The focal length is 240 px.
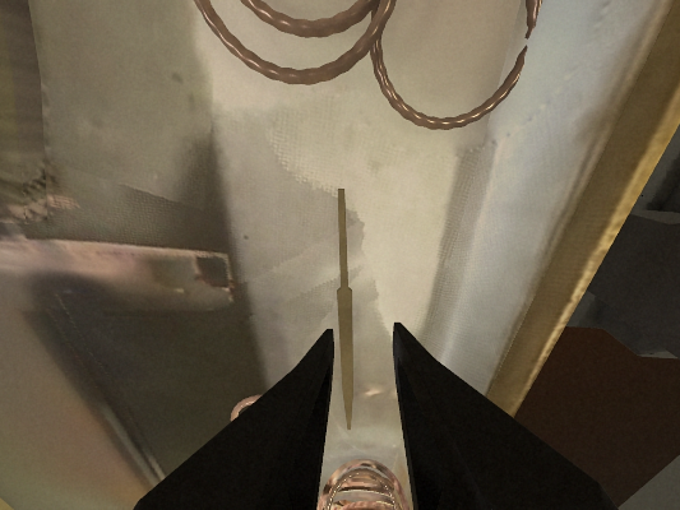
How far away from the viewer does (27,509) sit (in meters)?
0.276

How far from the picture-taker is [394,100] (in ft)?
0.278

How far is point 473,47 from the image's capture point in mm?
81

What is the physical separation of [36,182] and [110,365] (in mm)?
118

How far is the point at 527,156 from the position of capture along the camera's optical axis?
78mm

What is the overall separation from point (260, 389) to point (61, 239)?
0.442 ft

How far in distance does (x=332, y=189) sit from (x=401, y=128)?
3.8 centimetres

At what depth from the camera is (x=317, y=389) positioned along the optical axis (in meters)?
0.075

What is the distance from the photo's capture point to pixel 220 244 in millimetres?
125

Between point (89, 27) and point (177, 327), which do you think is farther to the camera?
point (177, 327)

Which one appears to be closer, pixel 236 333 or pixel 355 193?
pixel 355 193

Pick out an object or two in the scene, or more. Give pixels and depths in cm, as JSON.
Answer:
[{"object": "olive-brown file", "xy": [343, 302], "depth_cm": 12.8}, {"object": "twisted ring", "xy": [378, 21], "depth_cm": 6.8}, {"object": "copper ring", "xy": [387, 472], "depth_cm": 18.7}]

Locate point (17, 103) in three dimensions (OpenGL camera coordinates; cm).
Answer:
(-11.2, 5.4, -9.7)

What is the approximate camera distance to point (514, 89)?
0.079 m

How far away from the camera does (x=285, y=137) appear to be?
10.1 cm

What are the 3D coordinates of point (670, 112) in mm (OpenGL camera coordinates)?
(89, 38, -55)

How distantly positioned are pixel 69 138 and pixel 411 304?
169 millimetres

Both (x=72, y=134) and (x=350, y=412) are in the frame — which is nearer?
(x=72, y=134)
